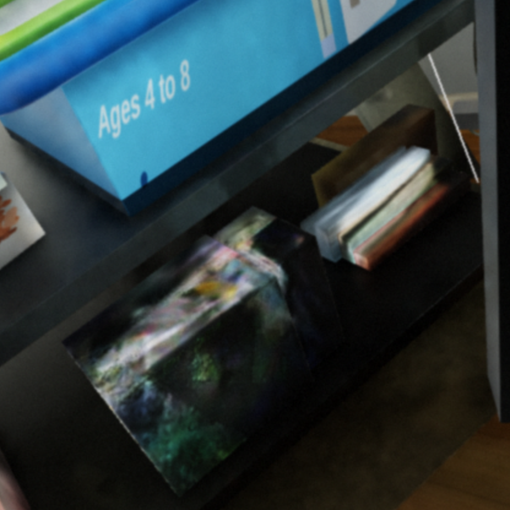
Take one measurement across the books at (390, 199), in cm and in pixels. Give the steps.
True size ≈ 11.3 cm
Edge pixels: (350, 146), (416, 234)
Apparent size = √((416 - 350)² + (234 - 146)²) = 110 px
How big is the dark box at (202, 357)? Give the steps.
True size ≈ 14.2 cm
Edge pixels: (119, 420), (283, 296)
Apparent size = √((283 - 119)² + (420 - 296)²) = 206 px
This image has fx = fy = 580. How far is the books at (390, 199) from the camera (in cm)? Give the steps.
Distance from the camera = focal length × true size / apparent size = 580 × 11.3 / 110 = 59.6 cm
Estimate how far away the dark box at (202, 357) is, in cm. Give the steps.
Distance from the camera = focal length × true size / apparent size = 580 × 14.2 / 206 = 40.0 cm
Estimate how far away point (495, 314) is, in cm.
41.9
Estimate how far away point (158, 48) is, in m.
0.326
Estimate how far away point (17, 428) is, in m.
0.562
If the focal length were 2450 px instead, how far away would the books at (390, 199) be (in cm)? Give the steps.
Distance from the camera = focal length × true size / apparent size = 2450 × 11.3 / 110 = 251.7 cm
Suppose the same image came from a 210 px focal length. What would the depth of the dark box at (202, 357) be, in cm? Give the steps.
Distance from the camera = focal length × true size / apparent size = 210 × 14.2 / 206 = 14.5 cm
